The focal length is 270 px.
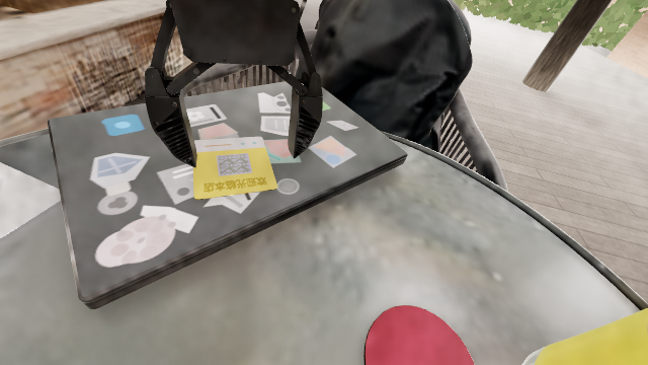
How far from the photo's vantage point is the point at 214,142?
0.302 metres

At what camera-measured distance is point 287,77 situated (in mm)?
221

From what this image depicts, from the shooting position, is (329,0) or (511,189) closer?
(329,0)

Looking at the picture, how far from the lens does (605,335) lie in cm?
15.3

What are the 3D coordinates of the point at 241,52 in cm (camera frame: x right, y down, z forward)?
(-5.8, -9.2, 18.8)

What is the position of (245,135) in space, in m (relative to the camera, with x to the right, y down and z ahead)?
(-0.095, -0.057, 0.324)

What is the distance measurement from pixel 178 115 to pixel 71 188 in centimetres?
12.2

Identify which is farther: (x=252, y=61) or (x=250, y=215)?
(x=250, y=215)

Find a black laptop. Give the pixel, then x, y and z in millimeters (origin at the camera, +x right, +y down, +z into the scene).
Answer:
(106, 180), at (-197, -1, 243)

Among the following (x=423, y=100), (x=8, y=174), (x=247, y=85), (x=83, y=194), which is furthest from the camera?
(x=247, y=85)

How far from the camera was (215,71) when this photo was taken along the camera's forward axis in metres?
0.539

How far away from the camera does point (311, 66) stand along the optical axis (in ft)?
0.738

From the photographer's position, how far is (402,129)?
53.3cm

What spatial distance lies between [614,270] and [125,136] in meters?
2.029

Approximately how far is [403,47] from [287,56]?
411 mm

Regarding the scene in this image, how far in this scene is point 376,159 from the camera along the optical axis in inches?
13.15

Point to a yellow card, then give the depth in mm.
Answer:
(222,161), 283 mm

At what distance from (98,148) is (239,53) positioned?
0.194 m

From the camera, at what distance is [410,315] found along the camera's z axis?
223 mm
